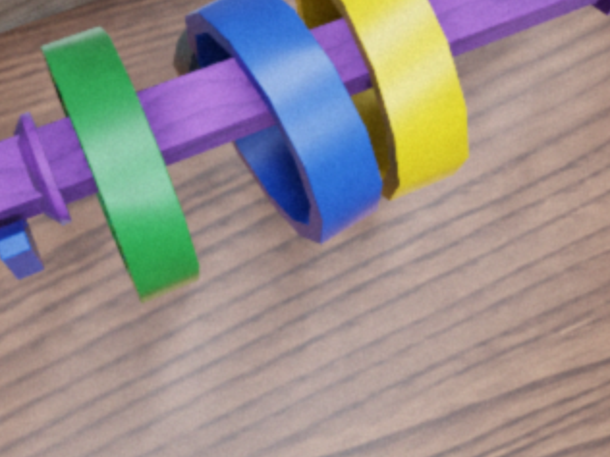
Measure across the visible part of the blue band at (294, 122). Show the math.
Physical size ≈ 5.9 cm
Endpoints: (208, 4), (363, 217)
Size in pixels = √((363 − 208)² + (217 − 4)²) = 263 px
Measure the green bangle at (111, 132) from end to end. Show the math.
Physical size ≈ 5.9 cm
Endpoints: (74, 35), (173, 289)
Size in pixels = √((173 − 74)² + (289 − 35)²) = 273 px
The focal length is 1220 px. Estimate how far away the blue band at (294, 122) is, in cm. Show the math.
Distance from the camera = focal length × physical size / size in pixels = 1220 × 5.9 / 263 = 27.4 cm
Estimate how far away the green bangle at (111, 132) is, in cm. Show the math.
Distance from the camera = focal length × physical size / size in pixels = 1220 × 5.9 / 273 = 26.4 cm
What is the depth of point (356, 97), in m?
0.319
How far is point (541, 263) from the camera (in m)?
0.386
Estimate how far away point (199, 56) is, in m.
0.296
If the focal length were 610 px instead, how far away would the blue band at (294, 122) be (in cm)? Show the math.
Distance from the camera = focal length × physical size / size in pixels = 610 × 5.9 / 263 = 13.7 cm
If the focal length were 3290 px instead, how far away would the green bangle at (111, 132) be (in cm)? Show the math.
Distance from the camera = focal length × physical size / size in pixels = 3290 × 5.9 / 273 = 71.1 cm
